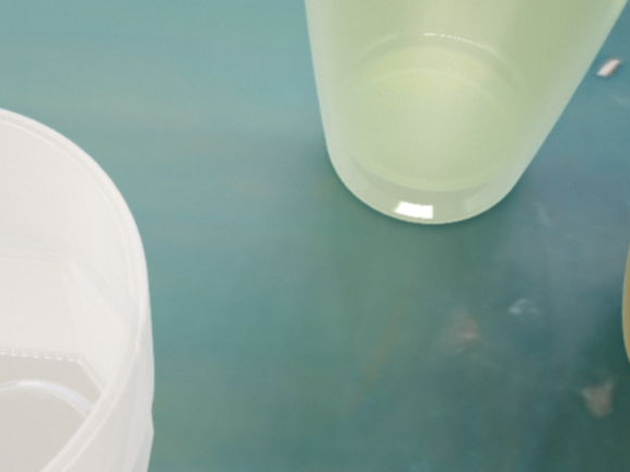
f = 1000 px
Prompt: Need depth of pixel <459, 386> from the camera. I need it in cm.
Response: Its depth is about 25.1 cm.

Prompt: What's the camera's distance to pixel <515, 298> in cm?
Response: Somewhere near 26.4 cm.

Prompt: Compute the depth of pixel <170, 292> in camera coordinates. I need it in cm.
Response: 26.2 cm, roughly.

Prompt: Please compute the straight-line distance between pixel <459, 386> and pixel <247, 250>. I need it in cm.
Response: My estimate is 6.6 cm.

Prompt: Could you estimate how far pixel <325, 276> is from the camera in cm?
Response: Looks like 26.6 cm.

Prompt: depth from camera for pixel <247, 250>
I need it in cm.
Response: Roughly 26.9 cm from the viewpoint.

